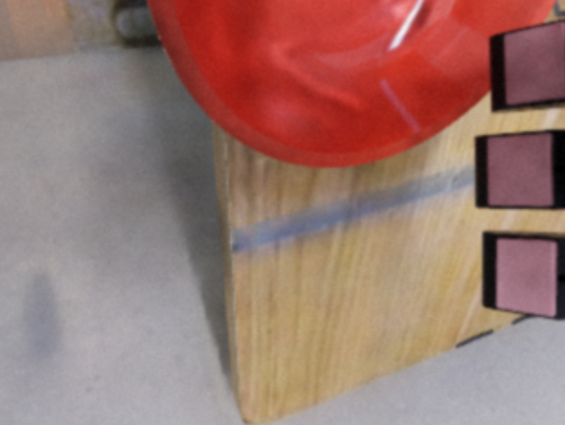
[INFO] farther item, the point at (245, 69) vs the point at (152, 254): The point at (152, 254)
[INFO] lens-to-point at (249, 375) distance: 36.3 centimeters
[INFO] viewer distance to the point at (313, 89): 21.1 centimeters
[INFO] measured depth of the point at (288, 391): 40.2 centimeters
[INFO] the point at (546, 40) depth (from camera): 14.9 centimeters
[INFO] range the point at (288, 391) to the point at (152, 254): 25.4 centimeters
